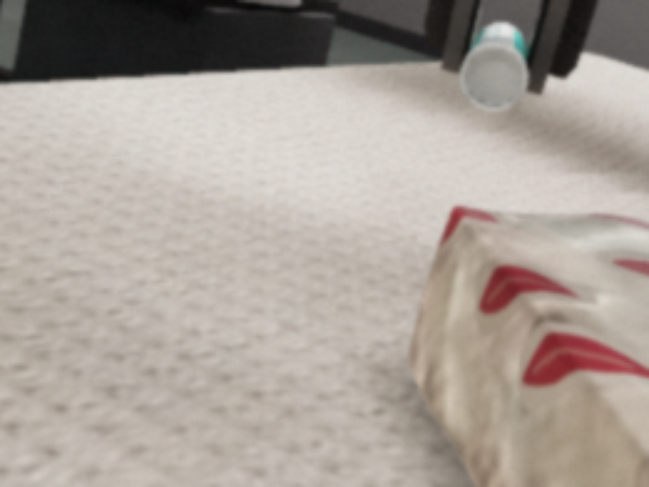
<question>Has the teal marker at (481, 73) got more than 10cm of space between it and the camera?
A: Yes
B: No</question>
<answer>A: Yes</answer>
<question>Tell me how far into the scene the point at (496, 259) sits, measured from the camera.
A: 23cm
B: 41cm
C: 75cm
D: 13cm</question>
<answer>A: 23cm</answer>
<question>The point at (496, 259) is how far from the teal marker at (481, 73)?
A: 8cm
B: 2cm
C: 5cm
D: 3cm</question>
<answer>A: 8cm</answer>
